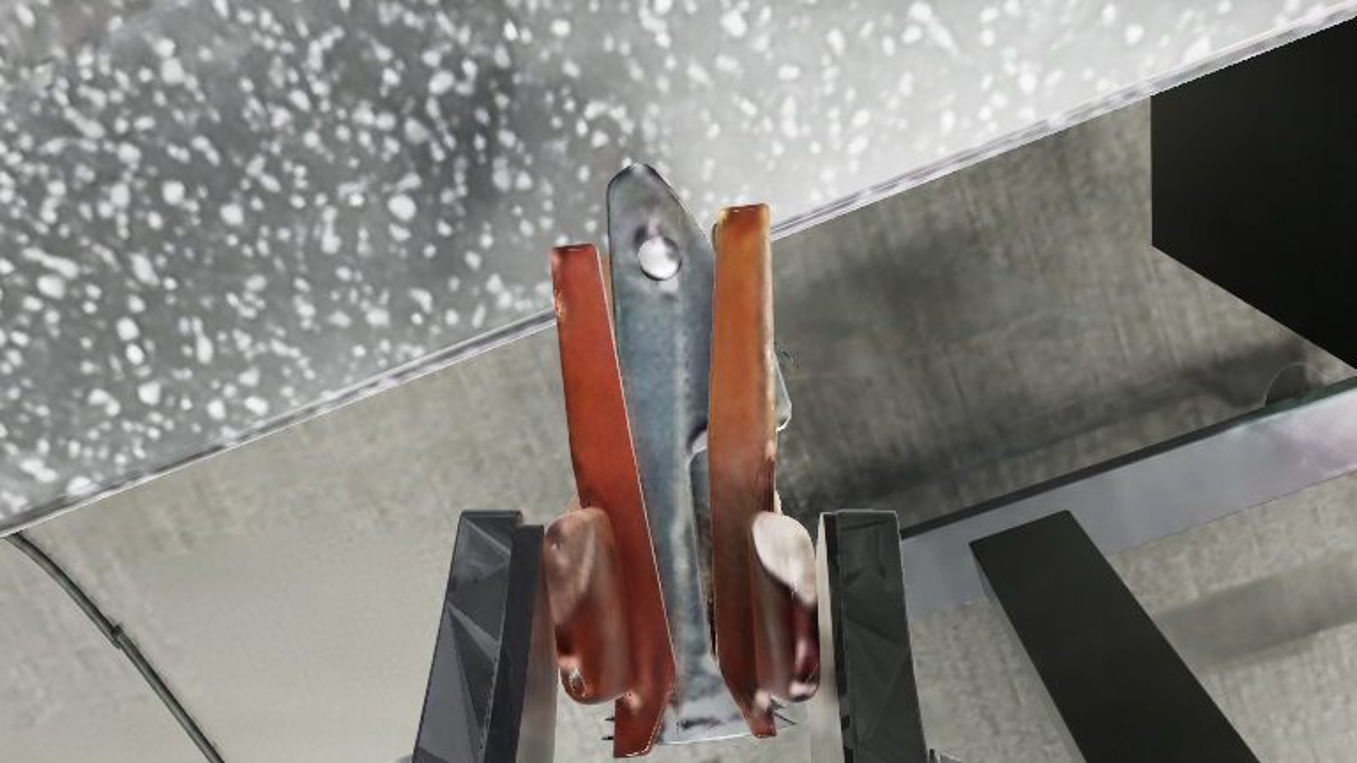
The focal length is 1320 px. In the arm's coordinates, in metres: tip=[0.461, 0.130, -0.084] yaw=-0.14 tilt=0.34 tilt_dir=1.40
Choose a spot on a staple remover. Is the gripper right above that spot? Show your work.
Staple remover: pixel (695, 355)
Spot straight below the gripper: (680, 577)
Error right in the image: about 0.001 m
Error up in the image: about 0.020 m
Image right, in the arm's axes = (cos(yaw), sin(yaw)) = (cos(-0.14), sin(-0.14)) = (0.990, -0.140)
Image up, in the arm's axes = (-sin(yaw), cos(yaw)) = (0.140, 0.990)
Move = error right * image right + error up * image up = 0.001 * (0.990, -0.140) + 0.020 * (0.140, 0.990) = (0.004, 0.020) m
New position = tip + move = (0.461, 0.130) + (0.004, 0.020) = (0.465, 0.150) m
Length of the move = sqrt(0.004^2 + 0.020^2) = 0.02040 m
Lined up (within 0.02 m)? 0.02040 >= 0.02, so no
